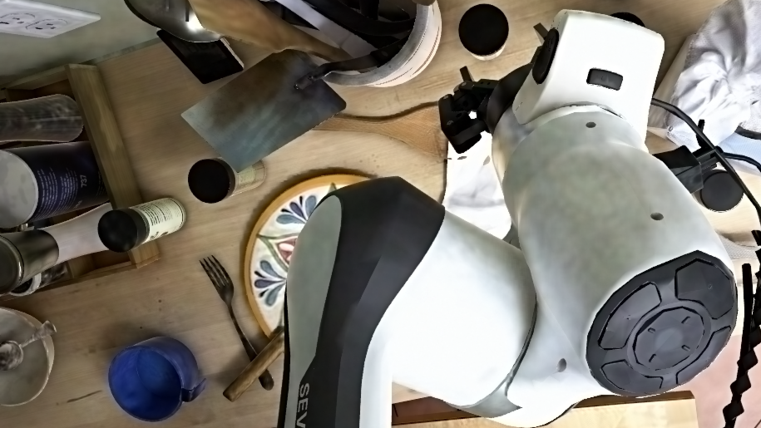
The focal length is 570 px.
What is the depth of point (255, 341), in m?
0.78
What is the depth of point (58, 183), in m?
0.65
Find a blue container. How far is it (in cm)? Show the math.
Position in the image: (166, 378)
Opposite edges: (136, 344), (173, 413)
Apparent size = √((173 - 136)² + (413 - 344)²) = 78 px
True size ≈ 10.6 cm
Depth = focal length × true size / apparent size = 570 × 10.6 / 78 = 77.5 cm
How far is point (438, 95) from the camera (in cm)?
69.3
